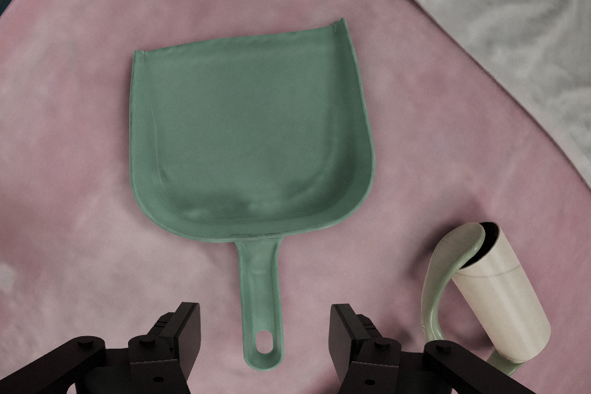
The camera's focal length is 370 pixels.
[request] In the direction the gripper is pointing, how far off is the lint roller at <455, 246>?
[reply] Around 64mm
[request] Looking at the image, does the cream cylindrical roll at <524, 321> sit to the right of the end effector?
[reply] Yes
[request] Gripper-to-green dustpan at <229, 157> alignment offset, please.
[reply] Left 22mm, up 72mm
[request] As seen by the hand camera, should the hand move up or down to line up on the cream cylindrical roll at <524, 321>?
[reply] Down
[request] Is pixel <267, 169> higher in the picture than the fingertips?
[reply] Yes
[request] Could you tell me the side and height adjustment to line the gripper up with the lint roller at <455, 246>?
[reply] Right 116mm, up 18mm
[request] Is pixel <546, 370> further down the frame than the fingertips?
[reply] Yes
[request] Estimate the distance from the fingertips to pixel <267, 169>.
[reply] Around 108mm
